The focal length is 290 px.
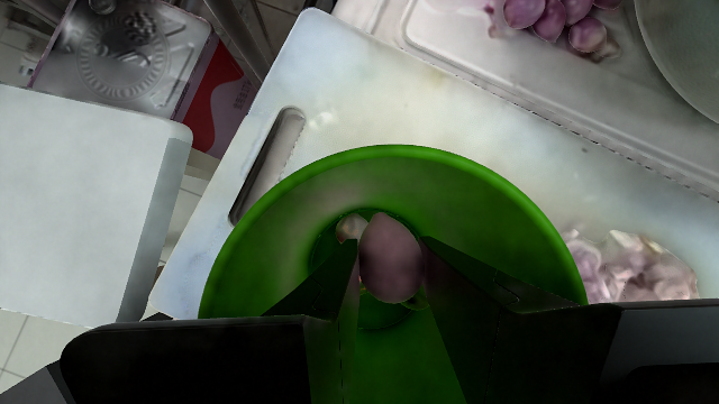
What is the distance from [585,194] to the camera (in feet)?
0.624

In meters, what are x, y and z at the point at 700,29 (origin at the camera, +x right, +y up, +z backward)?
(0.171, 0.086, -0.147)

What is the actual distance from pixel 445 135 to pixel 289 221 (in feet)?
0.429

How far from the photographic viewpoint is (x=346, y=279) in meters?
0.071

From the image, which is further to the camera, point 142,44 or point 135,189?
point 142,44

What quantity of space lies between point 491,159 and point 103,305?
0.486 meters

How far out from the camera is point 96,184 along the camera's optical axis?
0.390 metres

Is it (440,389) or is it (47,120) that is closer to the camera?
(440,389)

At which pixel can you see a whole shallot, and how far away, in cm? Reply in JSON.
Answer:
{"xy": [584, 29], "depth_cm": 19.7}

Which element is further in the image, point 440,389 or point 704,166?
point 704,166

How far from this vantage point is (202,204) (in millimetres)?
183

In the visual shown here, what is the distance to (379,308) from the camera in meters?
0.179

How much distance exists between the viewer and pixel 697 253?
0.622ft

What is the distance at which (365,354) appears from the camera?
15.3cm

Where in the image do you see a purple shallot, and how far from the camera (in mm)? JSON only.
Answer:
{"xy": [382, 274], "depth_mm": 92}

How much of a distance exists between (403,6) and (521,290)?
223mm

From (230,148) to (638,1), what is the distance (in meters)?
0.275

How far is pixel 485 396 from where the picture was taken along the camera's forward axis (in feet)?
0.215

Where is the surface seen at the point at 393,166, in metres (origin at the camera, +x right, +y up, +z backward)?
(0.010, 0.010, -0.085)
